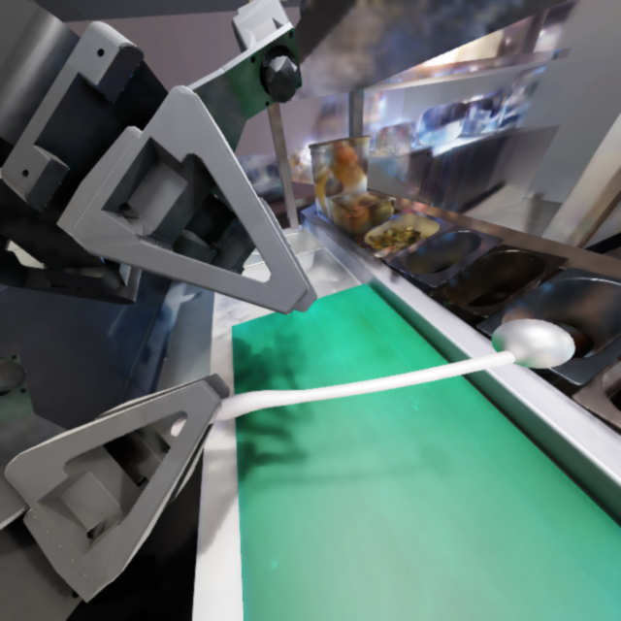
3D dist the spot at pixel (449, 577) to the spoon at (544, 343):
20.0cm
range to the spoon at (544, 343):
8.8cm
more distant: the spot at pixel (344, 147) or the spot at pixel (269, 179):
the spot at pixel (269, 179)
further back: the spot at pixel (366, 244) or the spot at pixel (231, 248):
the spot at pixel (366, 244)
camera proximity the spot at pixel (363, 343) vs the spot at pixel (447, 494):
the spot at pixel (447, 494)
the spot at pixel (449, 577) distance to camera:
15.2cm
